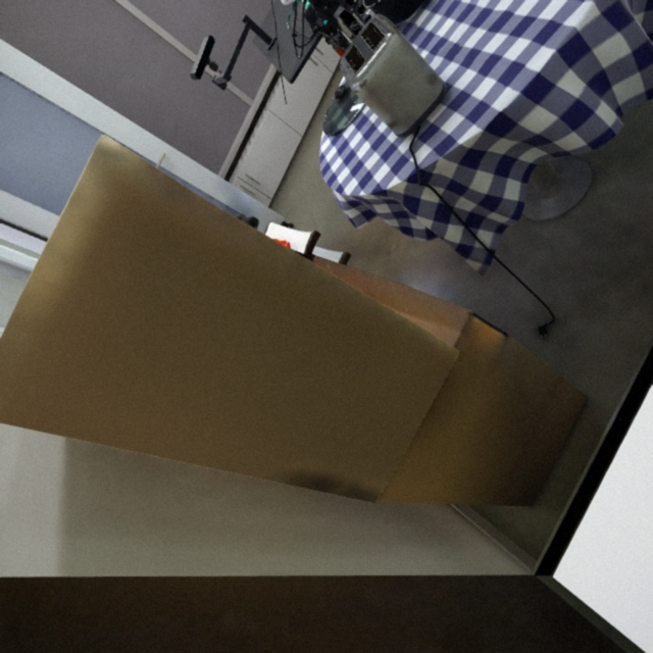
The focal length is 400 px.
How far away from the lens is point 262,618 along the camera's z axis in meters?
0.513

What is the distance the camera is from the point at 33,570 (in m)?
0.396

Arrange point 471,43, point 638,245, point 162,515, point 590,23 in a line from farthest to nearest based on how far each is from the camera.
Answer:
point 638,245
point 471,43
point 590,23
point 162,515

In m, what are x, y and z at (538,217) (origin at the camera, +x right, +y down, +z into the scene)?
(0.778, -0.399, 1.474)

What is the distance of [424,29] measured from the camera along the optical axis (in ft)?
3.639

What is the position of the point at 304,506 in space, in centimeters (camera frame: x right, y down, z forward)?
(-4.3, 35.3, 78.5)

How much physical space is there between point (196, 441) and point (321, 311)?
8.54 inches

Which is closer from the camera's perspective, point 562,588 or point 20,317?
point 20,317

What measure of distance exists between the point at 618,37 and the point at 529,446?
33.96 inches

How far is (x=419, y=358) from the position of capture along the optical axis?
60.2cm

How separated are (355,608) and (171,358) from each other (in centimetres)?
48.8

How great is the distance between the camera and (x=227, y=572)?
51.7cm

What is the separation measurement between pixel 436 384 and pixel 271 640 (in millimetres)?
405

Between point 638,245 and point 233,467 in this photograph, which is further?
point 638,245

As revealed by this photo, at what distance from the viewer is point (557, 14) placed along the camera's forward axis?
2.468 ft

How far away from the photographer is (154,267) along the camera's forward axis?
1.291 ft

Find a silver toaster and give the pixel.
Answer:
(389, 78)

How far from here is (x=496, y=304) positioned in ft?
4.895
